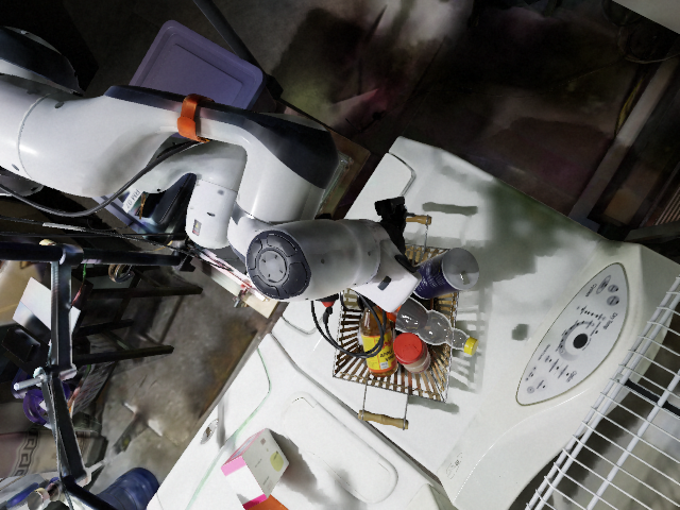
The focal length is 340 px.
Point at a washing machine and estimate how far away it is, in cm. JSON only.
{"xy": [205, 451], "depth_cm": 99.5}
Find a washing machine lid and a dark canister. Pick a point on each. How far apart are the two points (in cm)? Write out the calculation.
Washing machine lid: at (327, 434), depth ≈ 86.8 cm
Dark canister: at (460, 268), depth ≈ 67.2 cm
Difference in the image plane ≈ 50.4 cm
Depth difference = 86.8 - 67.2 = 19.6 cm
Straight-line distance = sqrt(difference in the image plane^2 + depth difference^2) = sqrt(50.4^2 + 19.6^2) = 54.1 cm
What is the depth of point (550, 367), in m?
0.71
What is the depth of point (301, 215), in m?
0.39
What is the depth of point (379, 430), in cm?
89.3
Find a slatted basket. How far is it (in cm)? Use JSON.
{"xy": [404, 425], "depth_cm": 70.3}
